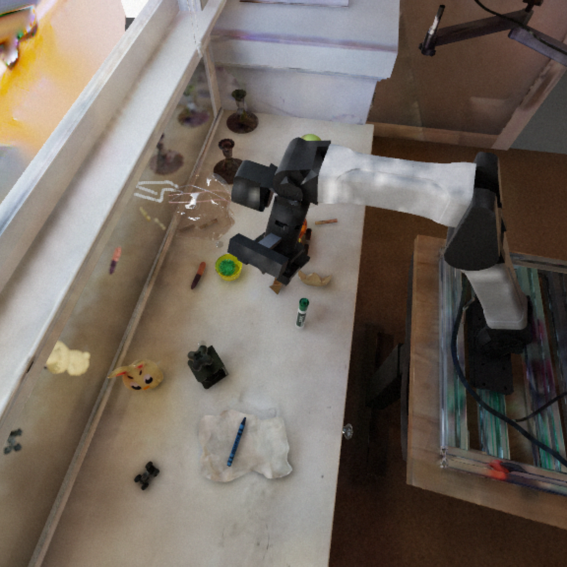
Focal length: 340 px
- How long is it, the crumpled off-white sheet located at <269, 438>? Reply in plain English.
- The maximum extent of the crumpled off-white sheet located at <269, 438> is roughly 147 mm.
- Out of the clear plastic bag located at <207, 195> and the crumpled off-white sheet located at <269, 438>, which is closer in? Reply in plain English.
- Of the clear plastic bag located at <207, 195> and the crumpled off-white sheet located at <269, 438>, the lower depth value goes to the crumpled off-white sheet.
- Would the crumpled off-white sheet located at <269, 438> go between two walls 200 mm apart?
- Yes.
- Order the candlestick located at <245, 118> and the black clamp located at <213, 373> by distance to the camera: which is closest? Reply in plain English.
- Weighing the candlestick located at <245, 118> against the black clamp located at <213, 373> for camera distance, the nearer is the black clamp.
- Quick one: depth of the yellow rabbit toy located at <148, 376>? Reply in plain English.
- The range from the camera to the yellow rabbit toy located at <148, 376> is 593 mm.
